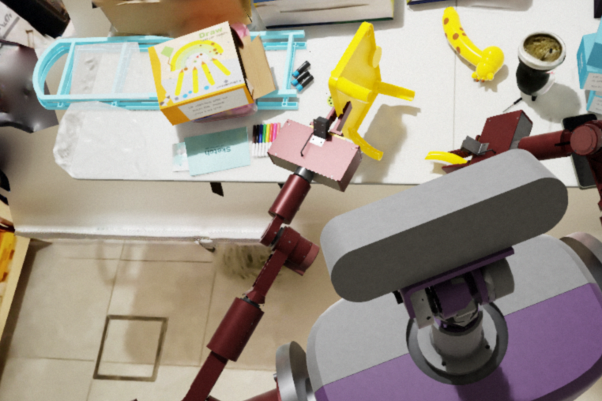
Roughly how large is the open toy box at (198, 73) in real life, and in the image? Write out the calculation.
True size ≈ 25.0 cm
Endpoints: (155, 86), (266, 54)
Size in the image = √((266 − 155)² + (86 − 54)²) = 116 px
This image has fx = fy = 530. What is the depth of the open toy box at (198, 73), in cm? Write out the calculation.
Distance = focal length × true size ÷ size in the image = 530 × 25.0 ÷ 116 = 114.2 cm
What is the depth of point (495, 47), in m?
1.163
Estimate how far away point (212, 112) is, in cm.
117.7
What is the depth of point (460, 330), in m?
0.421
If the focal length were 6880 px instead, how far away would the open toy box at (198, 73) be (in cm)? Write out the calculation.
Distance = focal length × true size ÷ size in the image = 6880 × 25.0 ÷ 116 = 1482.8 cm
